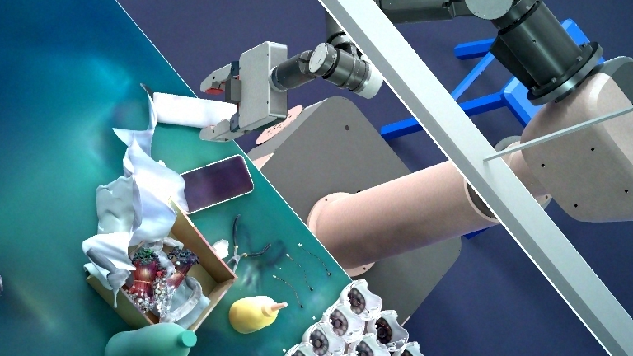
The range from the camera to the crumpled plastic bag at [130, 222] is 4.3m.
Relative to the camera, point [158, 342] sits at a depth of 4.2m.
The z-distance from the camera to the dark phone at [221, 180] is 4.5m.
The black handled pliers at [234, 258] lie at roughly 4.5m from the camera.
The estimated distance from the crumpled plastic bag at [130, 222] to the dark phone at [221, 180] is 0.3m.
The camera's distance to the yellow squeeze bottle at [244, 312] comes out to 4.4m.
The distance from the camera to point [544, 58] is 4.4m.
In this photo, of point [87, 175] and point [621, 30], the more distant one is point [621, 30].
